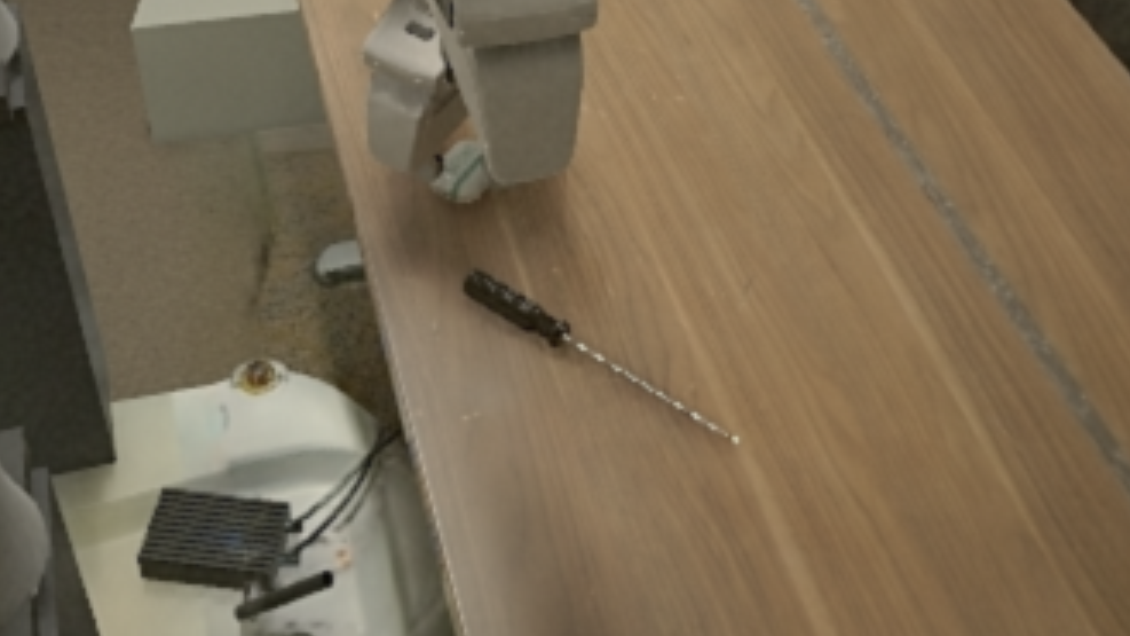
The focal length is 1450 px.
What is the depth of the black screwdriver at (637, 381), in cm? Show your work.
Real span ~ 23.5 cm
Edges: (466, 278), (737, 441)
Span in the image = sqrt((737 - 466)**2 + (441 - 278)**2) = 316 px
Depth = focal length * real span / span in the image = 1450 * 23.5 / 316 = 107.8 cm
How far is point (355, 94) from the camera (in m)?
1.24
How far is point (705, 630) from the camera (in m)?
0.91
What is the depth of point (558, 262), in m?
1.12
